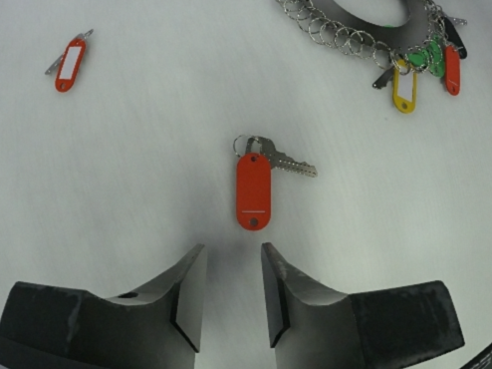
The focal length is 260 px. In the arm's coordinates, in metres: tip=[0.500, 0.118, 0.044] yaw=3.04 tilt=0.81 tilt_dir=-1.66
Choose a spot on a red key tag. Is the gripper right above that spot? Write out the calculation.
Red key tag: at (260, 187)
Spot straight below the gripper: (234, 236)
Gap right in the image ≈ 0.018 m
Gap up in the image ≈ 0.031 m
Image right, in the arm's axes = (cos(yaw), sin(yaw)) = (cos(3.04), sin(3.04)) = (-0.995, 0.101)
Image up, in the arm's axes = (-sin(yaw), cos(yaw)) = (-0.101, -0.995)
Move = gap right * image right + gap up * image up = 0.018 * (-0.995, 0.101) + 0.031 * (-0.101, -0.995) = (-0.021, -0.029) m
Goal = tip + move = (0.500, 0.118) + (-0.021, -0.029) = (0.479, 0.089) m
Length of the move = sqrt((-0.021)^2 + (-0.029)^2) = 0.036 m
Lined up (within 0.02 m)? 0.036 >= 0.02, so no
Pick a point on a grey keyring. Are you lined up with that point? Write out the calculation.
Grey keyring: at (399, 34)
Spot straight below the gripper: (234, 236)
Gap right in the image ≈ 0.138 m
Gap up in the image ≈ 0.161 m
Image right, in the arm's axes = (cos(yaw), sin(yaw)) = (cos(3.04), sin(3.04)) = (-0.995, 0.101)
Image up, in the arm's axes = (-sin(yaw), cos(yaw)) = (-0.101, -0.995)
Move = gap right * image right + gap up * image up = 0.138 * (-0.995, 0.101) + 0.161 * (-0.101, -0.995) = (-0.154, -0.146) m
Goal = tip + move = (0.500, 0.118) + (-0.154, -0.146) = (0.346, -0.028) m
Length of the move = sqrt((-0.154)^2 + (-0.146)^2) = 0.212 m
Lined up (within 0.02 m)? 0.212 >= 0.02, so no
